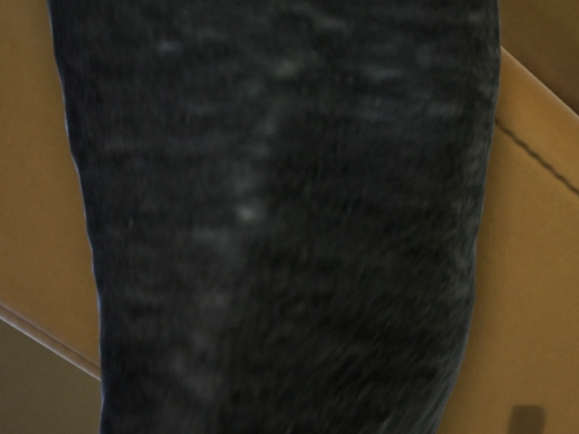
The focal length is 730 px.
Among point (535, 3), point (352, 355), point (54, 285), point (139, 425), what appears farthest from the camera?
point (535, 3)

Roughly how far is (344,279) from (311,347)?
10 millimetres

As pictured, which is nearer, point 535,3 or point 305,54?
point 305,54

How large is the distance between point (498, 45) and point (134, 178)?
64 millimetres

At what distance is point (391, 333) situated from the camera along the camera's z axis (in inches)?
4.13

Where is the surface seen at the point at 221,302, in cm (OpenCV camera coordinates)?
(-0.8, 1.0, 8.3)

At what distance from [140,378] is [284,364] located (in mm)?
18

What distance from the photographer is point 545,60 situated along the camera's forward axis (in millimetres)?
369

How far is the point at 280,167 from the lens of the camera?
0.090 meters

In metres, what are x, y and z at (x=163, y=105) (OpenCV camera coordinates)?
(-0.014, -0.013, 0.085)

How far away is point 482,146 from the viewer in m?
0.114

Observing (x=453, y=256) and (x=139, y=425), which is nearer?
(x=139, y=425)

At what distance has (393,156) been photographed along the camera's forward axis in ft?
0.339

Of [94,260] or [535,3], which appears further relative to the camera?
[535,3]

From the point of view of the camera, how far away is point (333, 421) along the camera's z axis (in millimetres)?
97

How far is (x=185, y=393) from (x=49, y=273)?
69 millimetres

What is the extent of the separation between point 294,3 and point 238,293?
0.039 meters

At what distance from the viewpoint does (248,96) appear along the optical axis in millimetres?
90

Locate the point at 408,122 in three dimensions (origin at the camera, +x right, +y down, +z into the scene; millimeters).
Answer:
(17, -14, 105)

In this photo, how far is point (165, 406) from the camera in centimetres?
7.9

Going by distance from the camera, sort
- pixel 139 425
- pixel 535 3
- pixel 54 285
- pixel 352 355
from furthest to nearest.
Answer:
pixel 535 3
pixel 54 285
pixel 352 355
pixel 139 425

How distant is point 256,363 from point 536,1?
31.6cm

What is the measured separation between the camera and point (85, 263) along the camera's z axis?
0.451ft
